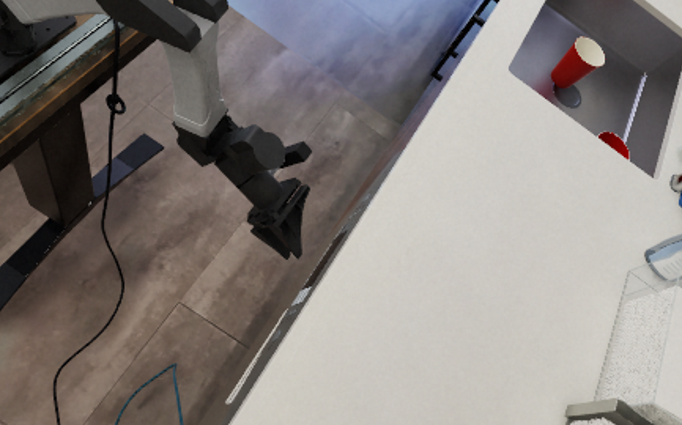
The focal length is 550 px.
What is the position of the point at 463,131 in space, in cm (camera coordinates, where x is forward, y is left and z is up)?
(101.2, -22.9, 15.1)

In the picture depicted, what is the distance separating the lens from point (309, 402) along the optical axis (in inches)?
28.58

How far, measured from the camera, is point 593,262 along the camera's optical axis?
985mm

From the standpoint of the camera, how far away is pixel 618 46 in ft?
5.042

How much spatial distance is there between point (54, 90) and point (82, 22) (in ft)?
0.489

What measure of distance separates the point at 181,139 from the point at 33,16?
247 mm

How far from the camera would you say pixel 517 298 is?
899mm

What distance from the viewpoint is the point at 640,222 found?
3.501ft

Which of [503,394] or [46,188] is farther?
[46,188]

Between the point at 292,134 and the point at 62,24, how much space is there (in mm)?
1036

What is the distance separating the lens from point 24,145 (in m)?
0.937

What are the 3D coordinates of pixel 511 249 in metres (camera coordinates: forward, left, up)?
(0.936, -0.295, -0.064)

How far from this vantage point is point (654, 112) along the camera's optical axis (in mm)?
1363

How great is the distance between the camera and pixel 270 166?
32.41 inches

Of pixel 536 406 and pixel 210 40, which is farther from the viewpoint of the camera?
pixel 536 406

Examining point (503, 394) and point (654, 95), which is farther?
point (654, 95)

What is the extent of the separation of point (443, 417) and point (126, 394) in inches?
38.22
